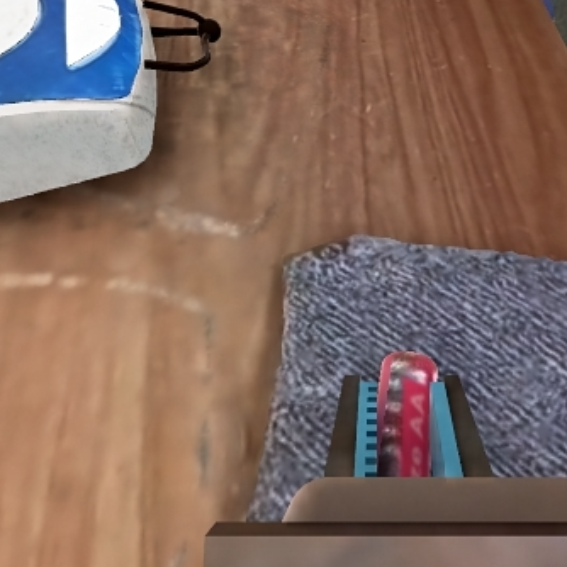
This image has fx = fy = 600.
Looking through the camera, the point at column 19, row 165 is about 0.200 metres away.
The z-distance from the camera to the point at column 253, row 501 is 0.163 metres.
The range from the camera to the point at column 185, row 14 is 0.233 metres.
